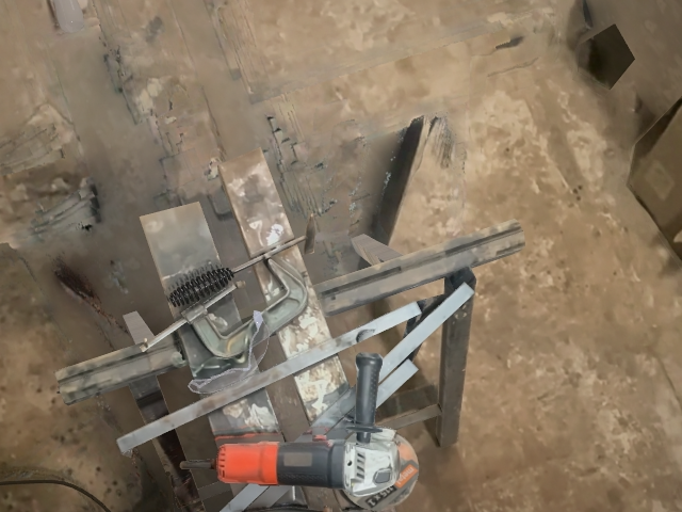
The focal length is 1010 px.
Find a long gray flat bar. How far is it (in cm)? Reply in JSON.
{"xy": [394, 316], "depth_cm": 153.8}
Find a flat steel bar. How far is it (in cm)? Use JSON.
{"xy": [395, 354], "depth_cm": 152.3}
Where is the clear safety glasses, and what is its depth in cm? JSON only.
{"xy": [199, 387], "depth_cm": 145.3}
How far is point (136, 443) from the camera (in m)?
1.453
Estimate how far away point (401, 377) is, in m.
1.515
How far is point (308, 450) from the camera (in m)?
1.401
